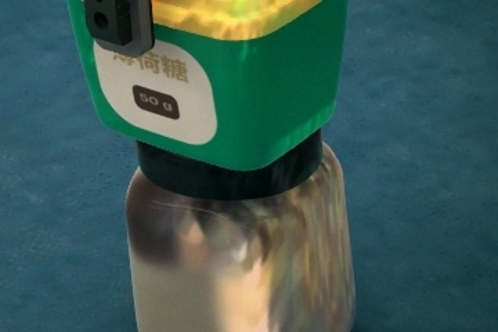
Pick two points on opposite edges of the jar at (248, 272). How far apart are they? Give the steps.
True span ≈ 8.3 cm
Opposite edges: (133, 285), (352, 261)
Span in the image = √((352 - 133)² + (285 - 261)²) = 220 px
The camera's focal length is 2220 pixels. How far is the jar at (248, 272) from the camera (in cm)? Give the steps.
Depth = focal length × true span / span in the image = 2220 × 8.3 / 220 = 83.8 cm
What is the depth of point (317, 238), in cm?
80.1
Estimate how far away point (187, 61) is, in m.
0.749
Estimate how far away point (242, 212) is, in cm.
78.4
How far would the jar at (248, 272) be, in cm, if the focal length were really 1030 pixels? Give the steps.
Depth = focal length × true span / span in the image = 1030 × 8.3 / 220 = 38.9 cm
